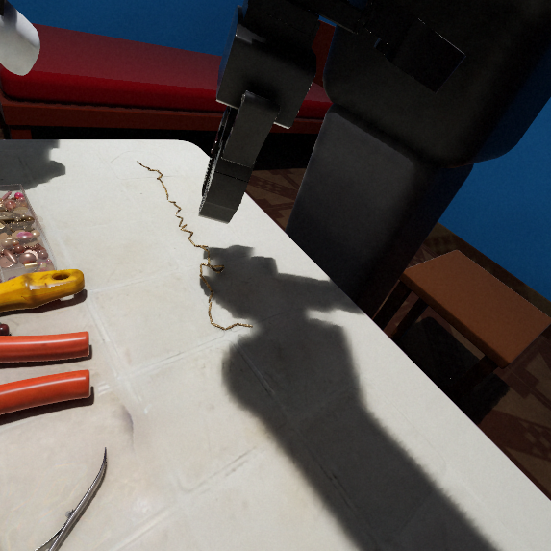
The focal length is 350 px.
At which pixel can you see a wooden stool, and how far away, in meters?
(465, 291), 0.967 meters

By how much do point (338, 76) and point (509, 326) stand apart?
803mm

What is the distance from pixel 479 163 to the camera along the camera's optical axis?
173.3 centimetres

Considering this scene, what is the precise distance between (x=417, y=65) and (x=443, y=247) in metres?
1.93

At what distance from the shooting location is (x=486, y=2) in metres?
0.28

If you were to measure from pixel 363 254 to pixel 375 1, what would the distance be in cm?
29.4

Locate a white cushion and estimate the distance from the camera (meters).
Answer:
(15,49), 0.319 meters

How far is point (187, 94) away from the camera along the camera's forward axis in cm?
146.8

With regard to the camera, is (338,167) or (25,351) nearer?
(25,351)

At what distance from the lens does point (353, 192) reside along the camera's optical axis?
17.66 inches

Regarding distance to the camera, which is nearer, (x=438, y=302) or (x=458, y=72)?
(x=458, y=72)

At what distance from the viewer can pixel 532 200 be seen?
1599mm

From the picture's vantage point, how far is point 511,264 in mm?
1727

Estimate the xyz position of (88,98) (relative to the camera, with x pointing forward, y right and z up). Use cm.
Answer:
(126.6, -68.2, 64.8)

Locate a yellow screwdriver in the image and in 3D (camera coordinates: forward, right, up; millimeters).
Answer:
(39, 285), at (271, -183, -7)

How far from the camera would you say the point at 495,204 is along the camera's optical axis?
67.64 inches

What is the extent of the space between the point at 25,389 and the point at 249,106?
22.1 centimetres

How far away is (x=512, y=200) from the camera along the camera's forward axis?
166.1 centimetres

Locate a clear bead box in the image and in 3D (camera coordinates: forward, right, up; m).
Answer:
(11, 265), at (0.298, -0.226, 0.008)

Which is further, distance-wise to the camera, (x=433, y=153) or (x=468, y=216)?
(x=468, y=216)

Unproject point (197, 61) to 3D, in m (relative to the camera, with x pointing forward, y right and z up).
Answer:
(1.859, -0.418, 1.155)
